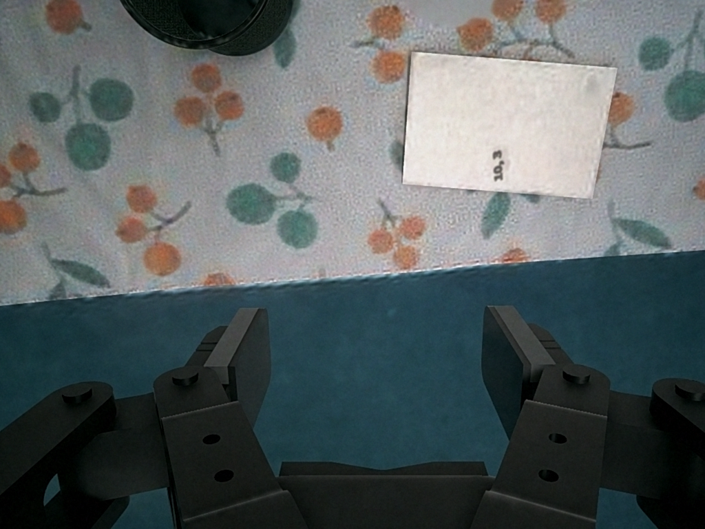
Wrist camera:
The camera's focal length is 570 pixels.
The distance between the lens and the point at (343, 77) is 15.8 inches.
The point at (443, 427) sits 18.9 inches from the camera.
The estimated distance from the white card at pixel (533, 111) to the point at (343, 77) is 5.4 inches.
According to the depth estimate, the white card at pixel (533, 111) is 15.8 inches from the camera.
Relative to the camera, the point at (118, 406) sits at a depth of 4.3 inches.
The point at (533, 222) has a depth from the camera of 16.8 inches.
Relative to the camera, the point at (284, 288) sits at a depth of 17.7 inches.
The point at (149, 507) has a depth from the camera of 20.2 inches.
